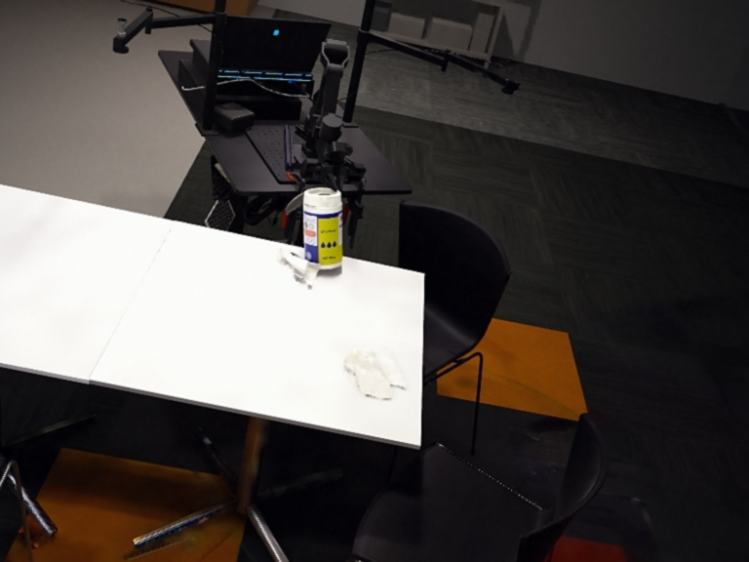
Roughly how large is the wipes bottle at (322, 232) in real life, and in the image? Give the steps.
Actual size: about 18.0 cm
Opposite edges: (322, 206), (322, 269)
Size in pixels = 269 - 206 = 63 px
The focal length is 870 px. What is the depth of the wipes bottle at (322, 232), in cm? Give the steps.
Distance = focal length * actual size / size in pixels = 870 * 18.0 / 63 = 248.6 cm
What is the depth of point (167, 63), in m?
3.37
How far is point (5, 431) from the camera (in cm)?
271.0
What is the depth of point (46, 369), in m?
1.92
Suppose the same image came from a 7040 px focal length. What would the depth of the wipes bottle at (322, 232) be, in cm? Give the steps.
Distance = focal length * actual size / size in pixels = 7040 * 18.0 / 63 = 2011.4 cm
